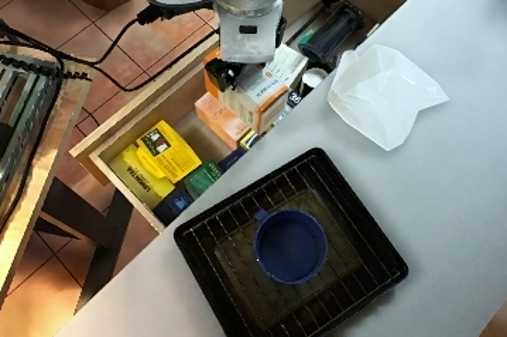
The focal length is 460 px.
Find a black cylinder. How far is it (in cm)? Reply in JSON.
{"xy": [343, 13], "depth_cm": 110.5}
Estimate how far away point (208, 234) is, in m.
0.749
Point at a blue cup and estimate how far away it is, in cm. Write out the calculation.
Pixel: (294, 247)
Edge pixels: (290, 209), (290, 283)
Span in pixels = 283 - 209 = 74 px
Physical span: about 11.3 cm
Distance = focal length * physical span / span in pixels = 460 * 11.3 / 74 = 70.2 cm
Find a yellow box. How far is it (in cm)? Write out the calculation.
Pixel: (157, 147)
Edge pixels: (151, 173), (184, 141)
Span in pixels = sqrt((184 - 151)^2 + (173 - 141)^2) = 46 px
Physical span: about 9.4 cm
Distance = focal length * physical span / span in pixels = 460 * 9.4 / 46 = 94.0 cm
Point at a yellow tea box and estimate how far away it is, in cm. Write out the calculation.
Pixel: (156, 188)
Edge pixels: (118, 153), (163, 199)
Span in pixels = sqrt((163 - 118)^2 + (199 - 153)^2) = 64 px
Physical span: about 13.8 cm
Distance = focal length * physical span / span in pixels = 460 * 13.8 / 64 = 99.2 cm
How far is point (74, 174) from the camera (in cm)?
176.8
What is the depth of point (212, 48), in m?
0.970
